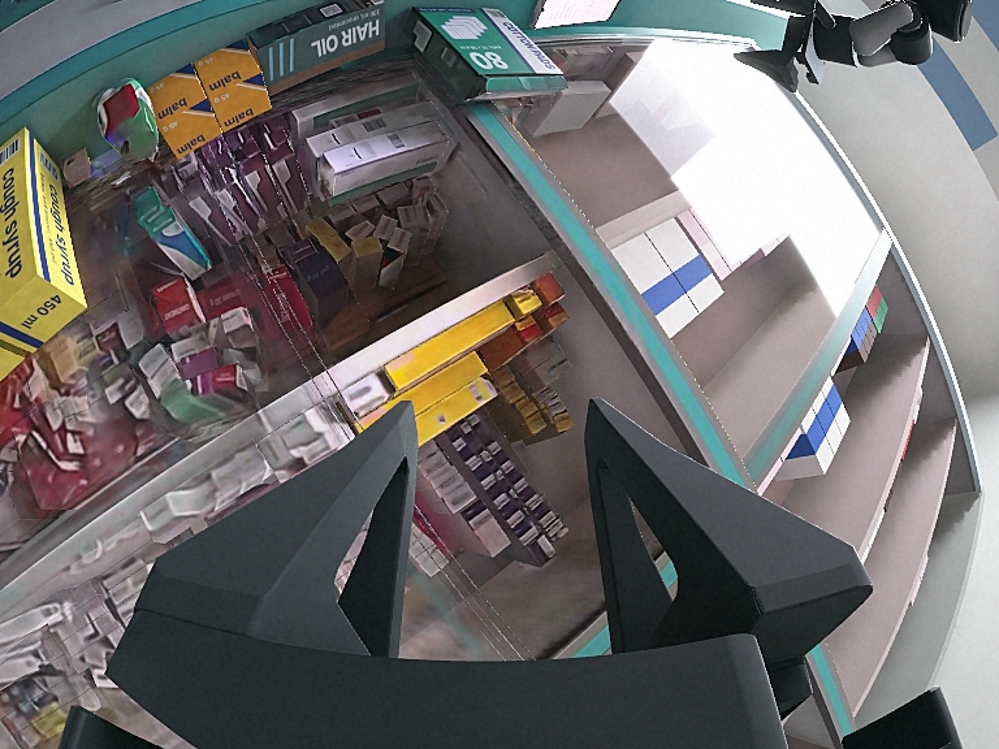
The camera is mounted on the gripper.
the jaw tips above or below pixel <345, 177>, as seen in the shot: below
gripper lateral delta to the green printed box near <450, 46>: left by 4 cm
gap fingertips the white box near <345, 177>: 40 cm
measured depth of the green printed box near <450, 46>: 38 cm
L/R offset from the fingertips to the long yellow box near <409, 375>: left by 7 cm
